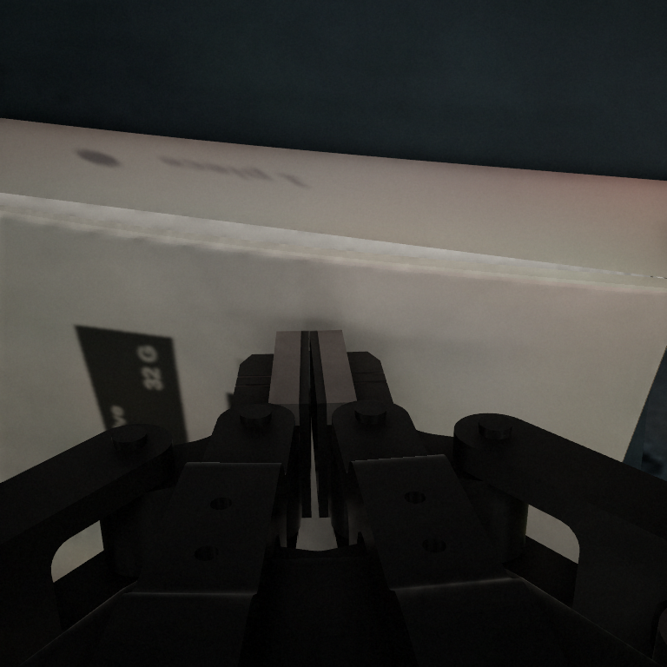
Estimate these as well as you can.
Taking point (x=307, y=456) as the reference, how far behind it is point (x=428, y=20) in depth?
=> About 25 mm
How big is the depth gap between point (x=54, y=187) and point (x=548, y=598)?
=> About 92 mm
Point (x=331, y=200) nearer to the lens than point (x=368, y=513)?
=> No
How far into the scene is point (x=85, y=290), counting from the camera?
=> About 175 mm
